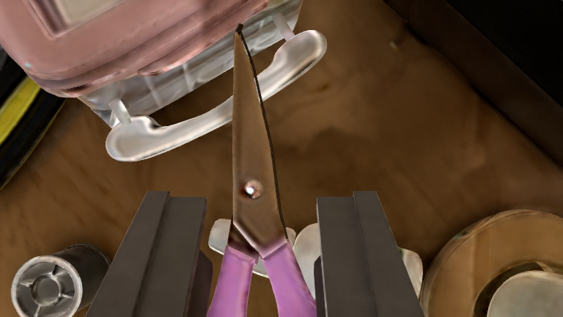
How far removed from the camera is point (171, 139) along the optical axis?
0.550 feet

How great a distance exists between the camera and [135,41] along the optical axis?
145 millimetres

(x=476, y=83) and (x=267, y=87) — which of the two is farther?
(x=476, y=83)

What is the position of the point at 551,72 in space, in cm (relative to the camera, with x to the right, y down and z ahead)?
(8.7, -2.8, 17.7)

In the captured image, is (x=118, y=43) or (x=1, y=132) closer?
(x=118, y=43)

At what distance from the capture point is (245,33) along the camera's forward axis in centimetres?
18.7

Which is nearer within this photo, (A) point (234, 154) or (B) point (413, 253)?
(A) point (234, 154)

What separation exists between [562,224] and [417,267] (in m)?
0.058

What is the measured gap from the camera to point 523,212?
0.661ft

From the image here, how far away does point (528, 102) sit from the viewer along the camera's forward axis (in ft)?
0.631

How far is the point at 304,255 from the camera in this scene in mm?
189

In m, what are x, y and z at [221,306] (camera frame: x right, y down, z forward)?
(-0.013, 0.032, 0.119)

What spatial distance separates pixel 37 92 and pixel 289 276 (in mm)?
146

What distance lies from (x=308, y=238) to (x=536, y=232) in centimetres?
8.5

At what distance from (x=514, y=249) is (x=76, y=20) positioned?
16.6 centimetres

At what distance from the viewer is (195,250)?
0.321 ft

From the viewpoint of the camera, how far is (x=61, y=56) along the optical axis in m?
0.139
